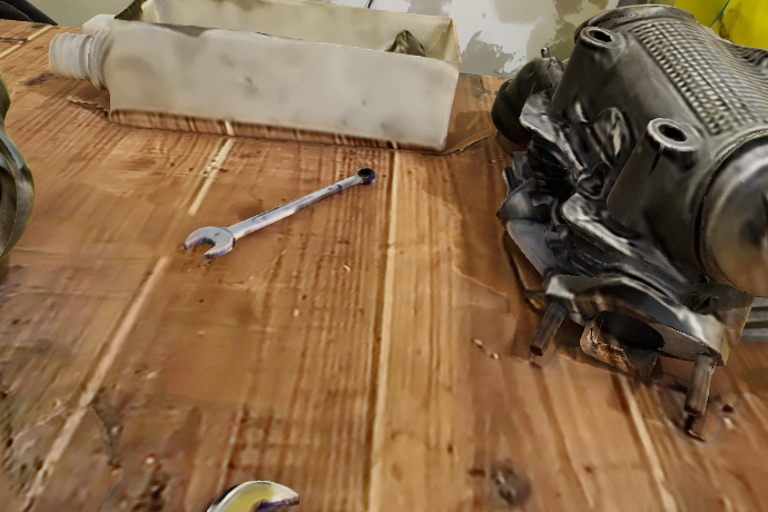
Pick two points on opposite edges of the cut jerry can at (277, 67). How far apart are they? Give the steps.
Actual span ≈ 23.6 cm
Edges: (51, 42), (456, 87)
Span in pixels = √((456 - 51)² + (87 - 42)²) = 407 px
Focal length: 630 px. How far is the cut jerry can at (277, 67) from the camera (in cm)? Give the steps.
Distance from the camera = focal length × actual span / span in pixels = 630 × 23.6 / 407 = 36.5 cm
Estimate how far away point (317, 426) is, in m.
0.216
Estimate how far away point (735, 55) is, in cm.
27.0
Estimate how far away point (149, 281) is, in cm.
26.4
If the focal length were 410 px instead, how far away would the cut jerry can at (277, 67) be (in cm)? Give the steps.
Distance from the camera = focal length × actual span / span in pixels = 410 × 23.6 / 407 = 23.8 cm
